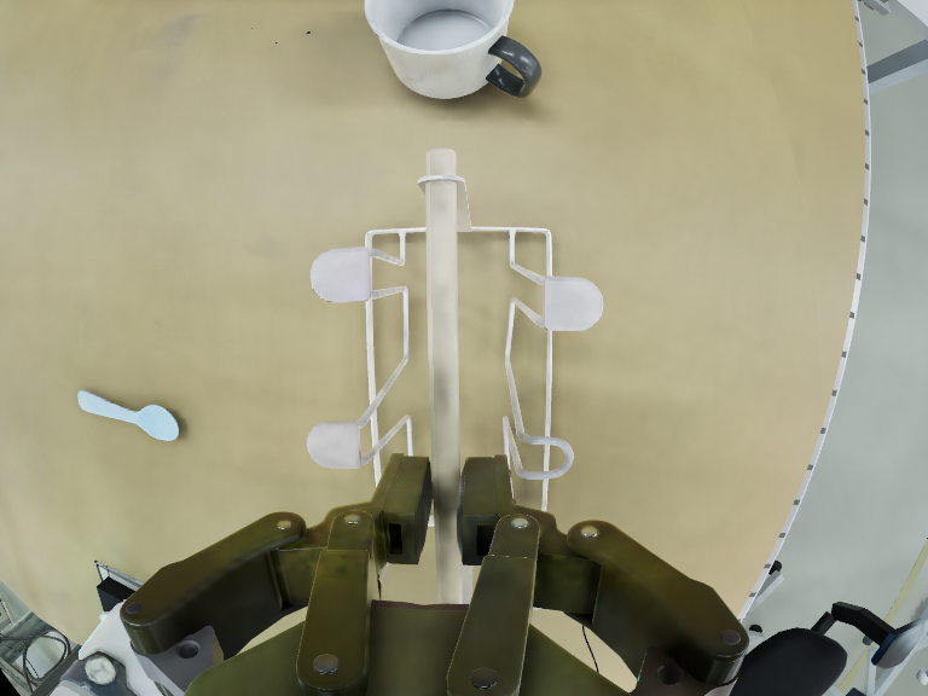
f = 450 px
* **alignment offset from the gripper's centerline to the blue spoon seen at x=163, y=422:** Left by 11.1 inches, then down by 1.8 inches
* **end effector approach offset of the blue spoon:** 6.7 inches
